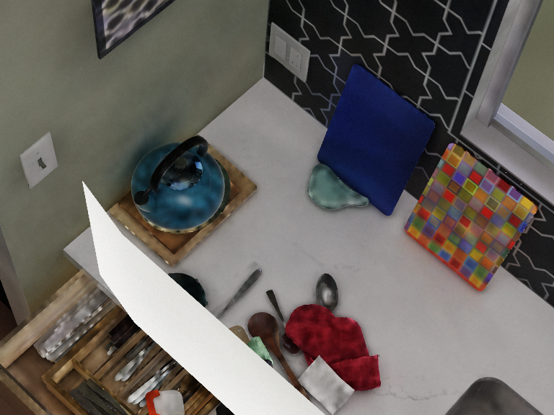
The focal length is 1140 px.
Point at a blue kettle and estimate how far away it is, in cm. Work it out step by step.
Position in the image: (171, 192)
Edges: (157, 146), (197, 226)
Span in the image = √((197 − 157)² + (226 − 146)²) = 89 px
Physical span ≈ 19.5 cm
Distance = focal length × physical span ÷ span in the image = 1140 × 19.5 ÷ 89 = 249.8 cm
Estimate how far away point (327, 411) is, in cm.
237.6
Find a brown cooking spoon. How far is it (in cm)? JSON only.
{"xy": [270, 326], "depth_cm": 244.8}
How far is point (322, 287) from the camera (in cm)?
248.8
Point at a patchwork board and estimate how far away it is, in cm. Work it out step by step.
Position in the image: (460, 207)
Edges: (426, 186), (510, 250)
Span in the image = √((510 − 426)² + (250 − 186)²) = 106 px
Physical span ≈ 22.7 cm
Distance = focal length × physical span ÷ span in the image = 1140 × 22.7 ÷ 106 = 244.1 cm
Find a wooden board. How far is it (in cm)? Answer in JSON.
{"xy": [142, 233], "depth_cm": 253.7}
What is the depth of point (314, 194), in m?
2.617
